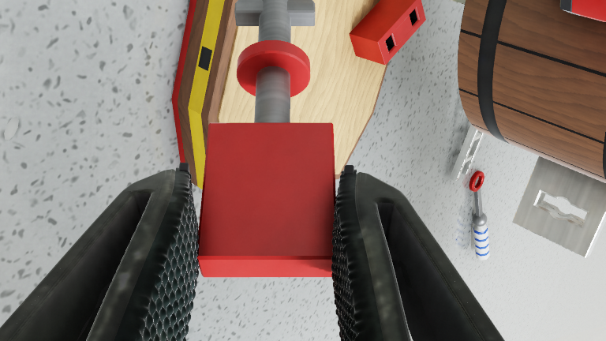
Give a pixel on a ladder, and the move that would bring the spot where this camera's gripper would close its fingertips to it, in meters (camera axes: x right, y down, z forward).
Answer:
(465,167), offset (0.131, -0.008, 0.396)

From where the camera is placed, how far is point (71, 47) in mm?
214

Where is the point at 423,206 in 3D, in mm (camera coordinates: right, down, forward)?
(90, 27, 474)

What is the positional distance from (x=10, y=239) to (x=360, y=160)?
21.0cm

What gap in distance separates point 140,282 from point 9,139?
0.164 metres

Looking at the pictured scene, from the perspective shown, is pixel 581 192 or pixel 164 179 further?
pixel 581 192

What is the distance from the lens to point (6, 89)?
0.667ft

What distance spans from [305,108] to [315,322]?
0.628 ft

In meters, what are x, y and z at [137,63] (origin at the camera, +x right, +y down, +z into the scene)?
(-0.062, -0.040, 0.236)

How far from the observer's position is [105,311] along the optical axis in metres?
0.065

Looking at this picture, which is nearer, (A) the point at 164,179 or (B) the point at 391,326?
(B) the point at 391,326

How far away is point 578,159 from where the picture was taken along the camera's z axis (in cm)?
18.1

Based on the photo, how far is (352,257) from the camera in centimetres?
7.5

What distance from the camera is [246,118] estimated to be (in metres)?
0.254

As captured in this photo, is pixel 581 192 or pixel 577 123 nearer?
pixel 577 123

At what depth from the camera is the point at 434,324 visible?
0.074 metres

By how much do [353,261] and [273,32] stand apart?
5.4 centimetres

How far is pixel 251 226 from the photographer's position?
0.091 metres
